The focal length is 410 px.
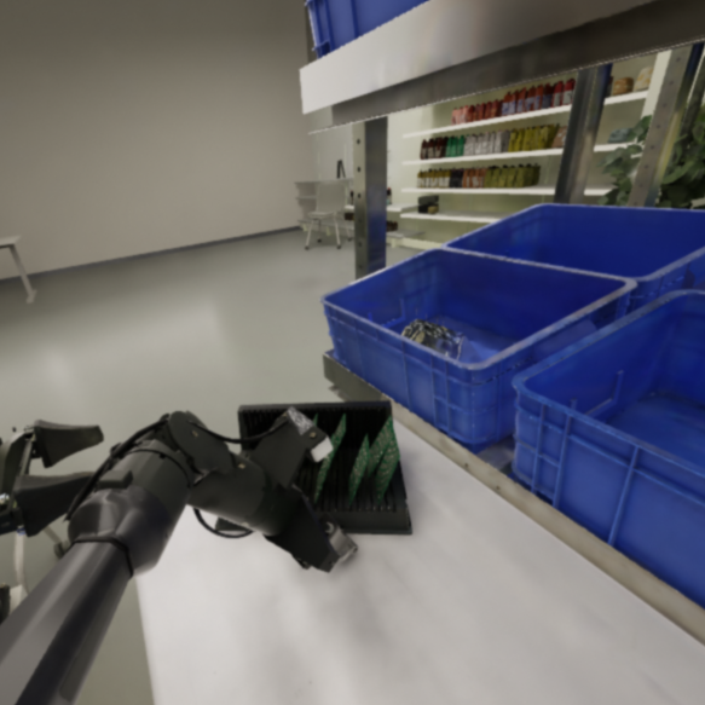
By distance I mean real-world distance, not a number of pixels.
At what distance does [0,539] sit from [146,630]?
154.6cm

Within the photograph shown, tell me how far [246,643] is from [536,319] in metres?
0.742

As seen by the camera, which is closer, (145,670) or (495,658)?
(495,658)

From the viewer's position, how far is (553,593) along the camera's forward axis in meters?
0.468

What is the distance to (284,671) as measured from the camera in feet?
1.204

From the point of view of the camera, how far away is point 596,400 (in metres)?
0.652

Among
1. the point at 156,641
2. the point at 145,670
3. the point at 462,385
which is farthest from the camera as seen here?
the point at 145,670

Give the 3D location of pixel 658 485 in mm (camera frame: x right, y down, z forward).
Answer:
(268, 132, 426)

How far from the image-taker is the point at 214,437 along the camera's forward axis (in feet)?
1.053

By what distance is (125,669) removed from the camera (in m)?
0.946

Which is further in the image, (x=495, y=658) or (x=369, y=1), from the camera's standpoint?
(x=369, y=1)

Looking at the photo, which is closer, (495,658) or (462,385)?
(495,658)

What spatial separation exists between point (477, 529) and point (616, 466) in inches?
7.04

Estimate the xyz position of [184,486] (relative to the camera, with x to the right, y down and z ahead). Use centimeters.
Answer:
(-11.8, 9.5, 25.5)

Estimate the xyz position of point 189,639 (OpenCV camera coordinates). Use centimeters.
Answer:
(-18.0, 31.5, 38.6)

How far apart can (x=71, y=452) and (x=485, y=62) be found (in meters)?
0.636

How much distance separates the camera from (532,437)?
53.4cm

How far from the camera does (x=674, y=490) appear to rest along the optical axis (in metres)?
0.411

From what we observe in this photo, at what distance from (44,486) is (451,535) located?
1.539ft

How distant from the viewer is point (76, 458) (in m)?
1.780

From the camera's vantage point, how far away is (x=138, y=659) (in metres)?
0.973

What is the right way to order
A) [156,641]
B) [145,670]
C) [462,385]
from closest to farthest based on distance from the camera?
[156,641] < [462,385] < [145,670]

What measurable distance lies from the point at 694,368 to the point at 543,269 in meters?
0.261
